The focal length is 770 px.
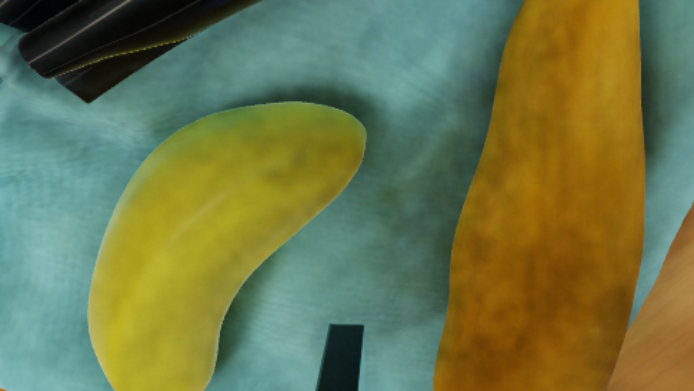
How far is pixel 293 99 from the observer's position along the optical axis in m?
0.15

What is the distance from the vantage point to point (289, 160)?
135mm

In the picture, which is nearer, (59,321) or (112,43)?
(112,43)

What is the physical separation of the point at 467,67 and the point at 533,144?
0.02 meters

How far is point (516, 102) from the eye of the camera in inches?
5.16

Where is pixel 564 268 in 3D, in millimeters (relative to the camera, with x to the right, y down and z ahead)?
(38, 13, 132)

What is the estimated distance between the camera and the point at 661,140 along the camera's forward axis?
140 mm

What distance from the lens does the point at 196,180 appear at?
0.14 m

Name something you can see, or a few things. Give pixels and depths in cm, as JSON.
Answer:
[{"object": "yellow banana", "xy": [242, 173], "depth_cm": 13.4}, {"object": "orange carrot", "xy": [563, 346], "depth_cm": 13.7}]

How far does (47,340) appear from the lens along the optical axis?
18.2 centimetres

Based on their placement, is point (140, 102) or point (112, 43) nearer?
point (112, 43)

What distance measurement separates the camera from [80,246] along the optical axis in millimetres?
175

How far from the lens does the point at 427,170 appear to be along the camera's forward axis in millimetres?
157

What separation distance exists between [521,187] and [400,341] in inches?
2.56

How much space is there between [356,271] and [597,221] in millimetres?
60

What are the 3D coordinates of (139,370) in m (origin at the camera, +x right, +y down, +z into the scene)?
(-0.040, 0.034, 0.155)

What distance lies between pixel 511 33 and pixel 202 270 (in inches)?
2.69

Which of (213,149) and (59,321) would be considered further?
(59,321)
